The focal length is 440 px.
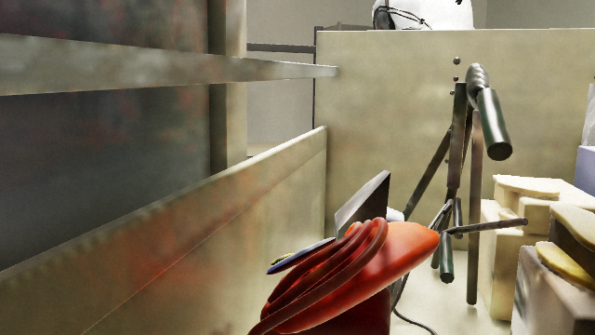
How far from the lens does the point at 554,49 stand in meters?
0.52

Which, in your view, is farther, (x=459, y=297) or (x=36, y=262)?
(x=459, y=297)

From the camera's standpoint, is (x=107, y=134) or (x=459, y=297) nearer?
(x=107, y=134)

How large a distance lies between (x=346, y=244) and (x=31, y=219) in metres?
0.14

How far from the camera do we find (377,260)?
0.757ft

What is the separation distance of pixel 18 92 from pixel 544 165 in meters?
0.58

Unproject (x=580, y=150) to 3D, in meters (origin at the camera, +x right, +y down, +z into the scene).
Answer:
(0.308, -0.019, 0.481)

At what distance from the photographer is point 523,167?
0.55 m

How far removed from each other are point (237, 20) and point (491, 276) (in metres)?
0.32

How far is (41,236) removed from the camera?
6.33 inches

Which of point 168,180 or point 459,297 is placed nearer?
point 168,180

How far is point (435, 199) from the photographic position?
0.58 metres

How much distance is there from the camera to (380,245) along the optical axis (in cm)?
21.8

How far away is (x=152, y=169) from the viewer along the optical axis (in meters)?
0.23

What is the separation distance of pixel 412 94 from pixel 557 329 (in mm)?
352

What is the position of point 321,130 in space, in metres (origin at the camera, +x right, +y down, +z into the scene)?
(0.030, -0.046, 0.551)

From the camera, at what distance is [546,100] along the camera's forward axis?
53.4cm
